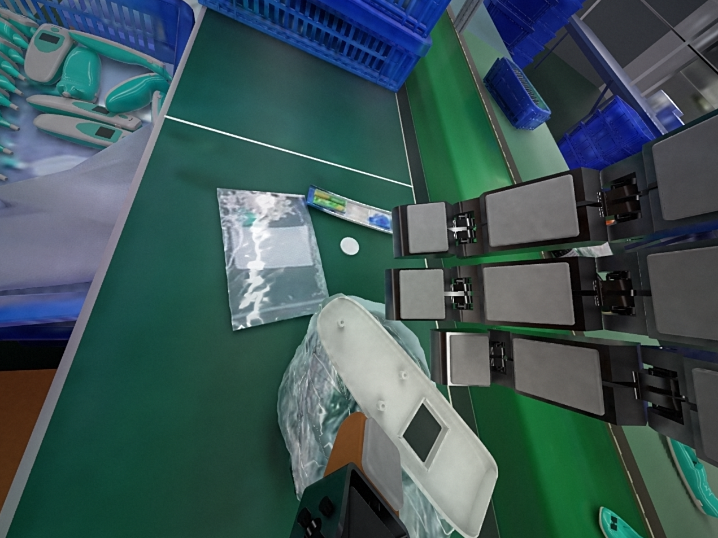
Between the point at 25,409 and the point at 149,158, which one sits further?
the point at 25,409

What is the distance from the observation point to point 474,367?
12.7 centimetres

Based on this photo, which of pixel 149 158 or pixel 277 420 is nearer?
pixel 277 420

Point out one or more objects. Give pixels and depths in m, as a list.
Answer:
- thermometer (59, 124): 0.356 m

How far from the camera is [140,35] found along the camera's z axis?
2.340 feet

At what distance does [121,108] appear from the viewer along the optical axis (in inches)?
15.39

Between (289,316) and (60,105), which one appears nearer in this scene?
(289,316)

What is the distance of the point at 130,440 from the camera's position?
0.561 ft

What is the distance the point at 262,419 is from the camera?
0.21m

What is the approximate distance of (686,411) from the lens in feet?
0.27

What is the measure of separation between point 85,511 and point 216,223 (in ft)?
0.77

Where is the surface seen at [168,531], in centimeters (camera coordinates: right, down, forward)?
(-13.4, 18.3, 16.3)

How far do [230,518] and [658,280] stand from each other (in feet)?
0.95

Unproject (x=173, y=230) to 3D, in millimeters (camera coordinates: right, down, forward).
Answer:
(-187, -39, 234)

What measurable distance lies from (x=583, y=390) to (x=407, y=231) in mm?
105

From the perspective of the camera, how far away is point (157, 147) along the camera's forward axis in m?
0.26

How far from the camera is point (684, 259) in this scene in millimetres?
71

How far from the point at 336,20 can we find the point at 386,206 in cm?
33.8
